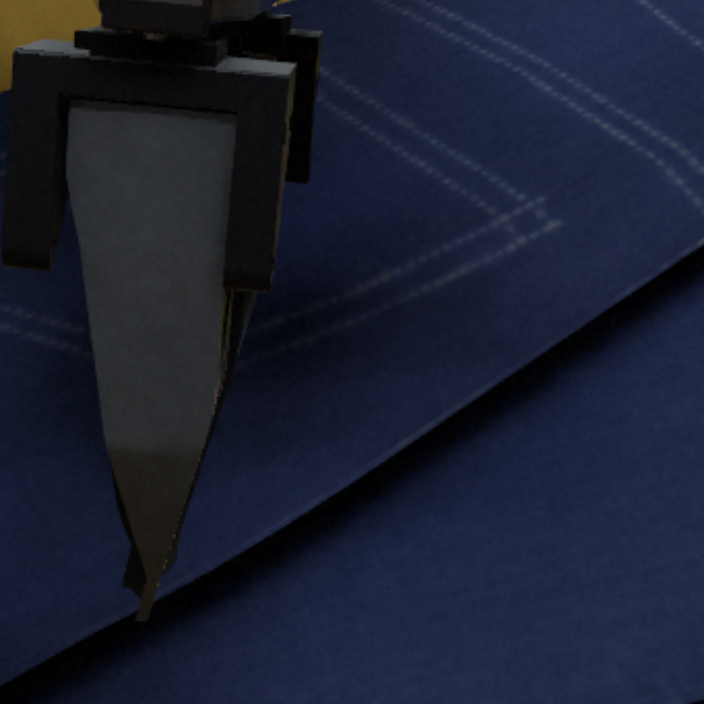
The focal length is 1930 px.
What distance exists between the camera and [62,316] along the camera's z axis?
44.3 centimetres

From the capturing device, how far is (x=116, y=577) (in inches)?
15.92

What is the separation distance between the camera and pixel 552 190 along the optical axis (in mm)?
460

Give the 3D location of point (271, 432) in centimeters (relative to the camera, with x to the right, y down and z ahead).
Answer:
(-1.8, 1.8, 42.3)

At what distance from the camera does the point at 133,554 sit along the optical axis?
0.318 m

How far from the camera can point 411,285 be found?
0.444 meters

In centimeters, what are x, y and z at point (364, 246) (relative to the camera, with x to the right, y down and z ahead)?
(0.3, -2.5, 45.1)

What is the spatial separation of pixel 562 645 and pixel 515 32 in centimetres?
17.4

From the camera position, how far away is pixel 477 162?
18.57 inches

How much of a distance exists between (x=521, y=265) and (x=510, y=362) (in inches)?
1.00

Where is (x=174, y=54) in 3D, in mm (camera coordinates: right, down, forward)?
(-25, -42, 272)

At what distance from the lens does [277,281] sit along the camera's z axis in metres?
0.445

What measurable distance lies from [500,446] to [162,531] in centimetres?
16.2

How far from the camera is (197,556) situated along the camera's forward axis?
0.408m

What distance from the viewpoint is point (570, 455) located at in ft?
1.479
